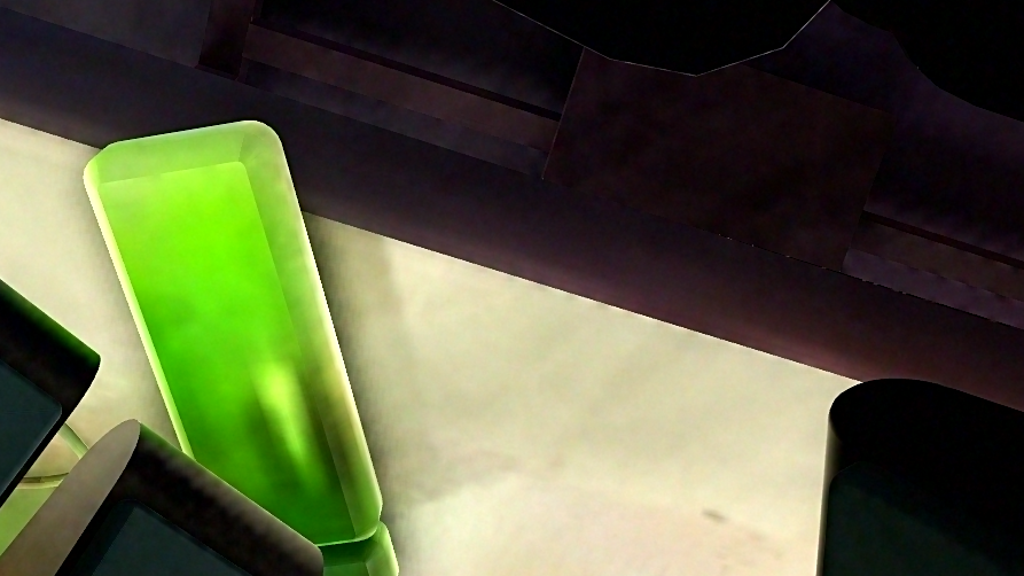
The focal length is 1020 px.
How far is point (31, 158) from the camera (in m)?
0.144
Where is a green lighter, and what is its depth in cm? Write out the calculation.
Pixel: (178, 212)
Endpoints: (162, 397), (339, 347)
Apparent span = √((339 - 162)² + (397 - 347)²) = 184 px
Real span ≈ 2.6 cm
Distance from the camera = focal length · real span / apparent span = 1020 · 2.6 / 184 = 14.4 cm
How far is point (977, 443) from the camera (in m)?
0.088
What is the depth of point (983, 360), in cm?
17.7
